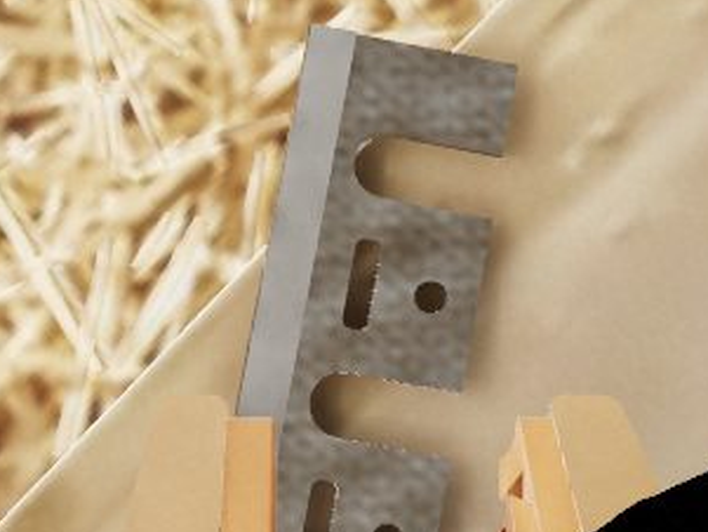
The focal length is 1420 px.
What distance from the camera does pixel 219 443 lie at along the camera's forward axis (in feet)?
0.28

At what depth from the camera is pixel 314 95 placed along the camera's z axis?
0.16 meters

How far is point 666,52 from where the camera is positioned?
169mm

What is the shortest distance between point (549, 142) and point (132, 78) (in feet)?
0.29

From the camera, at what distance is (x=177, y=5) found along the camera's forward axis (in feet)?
0.76

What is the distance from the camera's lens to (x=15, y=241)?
224 mm

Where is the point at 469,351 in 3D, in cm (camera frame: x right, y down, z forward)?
(1.3, 1.0, 16.4)

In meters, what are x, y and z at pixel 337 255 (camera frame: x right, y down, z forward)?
(-0.002, -0.001, 0.161)

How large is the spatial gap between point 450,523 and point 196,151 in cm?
8.9

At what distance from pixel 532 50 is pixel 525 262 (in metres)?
0.03

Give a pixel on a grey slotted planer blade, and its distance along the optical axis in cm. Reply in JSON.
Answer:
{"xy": [417, 81], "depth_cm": 16.4}

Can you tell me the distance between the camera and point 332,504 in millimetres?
162

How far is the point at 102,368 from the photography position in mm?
224

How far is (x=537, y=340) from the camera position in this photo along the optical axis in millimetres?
165
